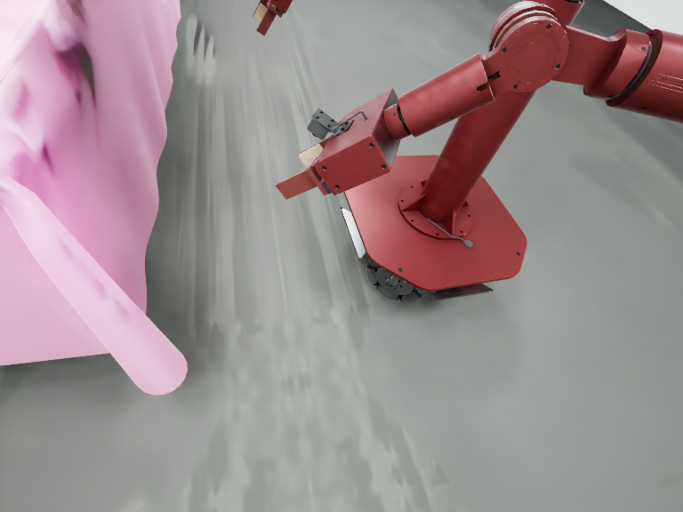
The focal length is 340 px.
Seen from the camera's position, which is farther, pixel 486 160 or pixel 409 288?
pixel 409 288

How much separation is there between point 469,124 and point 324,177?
0.603 m

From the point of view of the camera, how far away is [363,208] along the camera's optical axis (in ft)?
3.452

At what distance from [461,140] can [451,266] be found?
0.347 metres

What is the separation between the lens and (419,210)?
1.073m

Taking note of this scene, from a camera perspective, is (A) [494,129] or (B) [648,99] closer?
(B) [648,99]

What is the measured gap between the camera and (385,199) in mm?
1095

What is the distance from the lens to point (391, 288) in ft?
3.565

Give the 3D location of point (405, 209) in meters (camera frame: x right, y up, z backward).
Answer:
(0.199, 0.146, -1.053)

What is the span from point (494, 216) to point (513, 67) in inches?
35.73

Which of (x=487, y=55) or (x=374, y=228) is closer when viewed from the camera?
(x=487, y=55)

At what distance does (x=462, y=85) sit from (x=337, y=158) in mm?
136

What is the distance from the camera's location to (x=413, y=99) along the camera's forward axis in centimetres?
34.3

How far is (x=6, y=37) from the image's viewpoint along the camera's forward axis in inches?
16.94

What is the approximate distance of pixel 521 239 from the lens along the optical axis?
109.6cm

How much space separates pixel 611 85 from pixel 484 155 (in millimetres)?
559

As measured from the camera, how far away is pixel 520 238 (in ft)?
3.603

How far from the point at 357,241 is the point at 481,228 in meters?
0.408

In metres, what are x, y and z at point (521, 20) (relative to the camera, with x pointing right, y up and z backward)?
(0.160, 0.209, -0.298)

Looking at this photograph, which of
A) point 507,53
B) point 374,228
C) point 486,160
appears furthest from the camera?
point 374,228

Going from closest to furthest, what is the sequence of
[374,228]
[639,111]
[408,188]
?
[639,111] → [374,228] → [408,188]

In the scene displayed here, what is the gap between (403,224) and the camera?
1041 mm

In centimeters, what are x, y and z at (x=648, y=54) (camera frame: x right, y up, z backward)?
(27.4, 17.9, -29.9)
